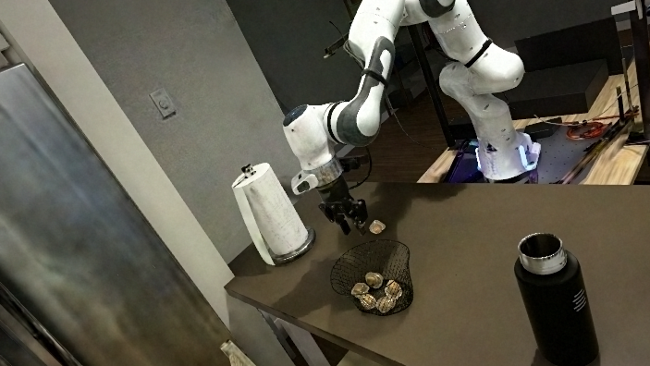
the point at (333, 47) depth value - 1.5 m.
the black water bottle at (550, 266) camera depth - 0.6 m.
d(the black rectangular panel at (536, 57), the silver paper towel holder at (309, 244)) - 1.3 m.
